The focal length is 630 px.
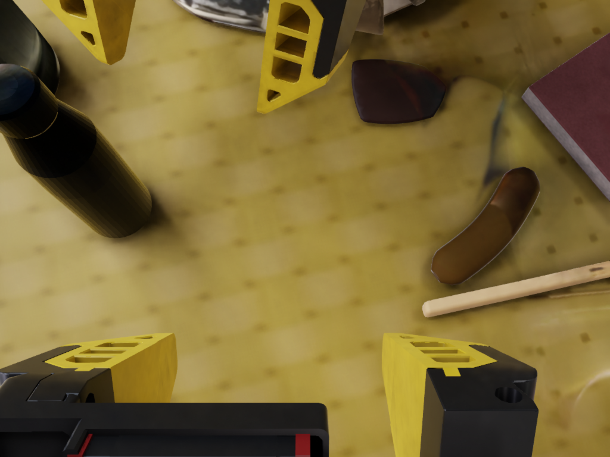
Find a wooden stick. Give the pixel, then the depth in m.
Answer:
[514, 287], 0.303 m

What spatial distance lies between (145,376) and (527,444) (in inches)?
3.96

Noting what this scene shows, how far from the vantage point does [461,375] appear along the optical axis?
0.474ft

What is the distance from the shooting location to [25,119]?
215 millimetres

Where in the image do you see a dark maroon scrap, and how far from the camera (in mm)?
[393, 86], 337 mm

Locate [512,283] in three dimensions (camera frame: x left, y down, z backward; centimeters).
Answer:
(-10.0, 2.6, -30.4)

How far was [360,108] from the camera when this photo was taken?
33.4cm

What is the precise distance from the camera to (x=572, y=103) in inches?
12.76

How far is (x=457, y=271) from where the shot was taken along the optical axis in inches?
11.93

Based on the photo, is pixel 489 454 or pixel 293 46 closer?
pixel 489 454

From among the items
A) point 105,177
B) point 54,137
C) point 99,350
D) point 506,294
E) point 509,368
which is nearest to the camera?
point 509,368

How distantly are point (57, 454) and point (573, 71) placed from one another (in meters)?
0.304

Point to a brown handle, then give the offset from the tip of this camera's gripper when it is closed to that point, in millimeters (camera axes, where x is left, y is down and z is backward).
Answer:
(476, 250), offset (-91, -30, -94)

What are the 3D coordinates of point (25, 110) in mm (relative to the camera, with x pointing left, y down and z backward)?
(94, -40, -212)

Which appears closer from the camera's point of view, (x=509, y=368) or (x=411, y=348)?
(x=509, y=368)

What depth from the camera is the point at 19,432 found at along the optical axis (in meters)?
0.126

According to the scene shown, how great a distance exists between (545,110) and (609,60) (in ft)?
0.147

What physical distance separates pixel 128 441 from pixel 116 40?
0.632 ft

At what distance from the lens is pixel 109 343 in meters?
0.187

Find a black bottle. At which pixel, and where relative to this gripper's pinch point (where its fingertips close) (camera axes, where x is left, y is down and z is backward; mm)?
[72,163], offset (81, -66, -32)

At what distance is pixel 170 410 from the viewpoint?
0.124 m
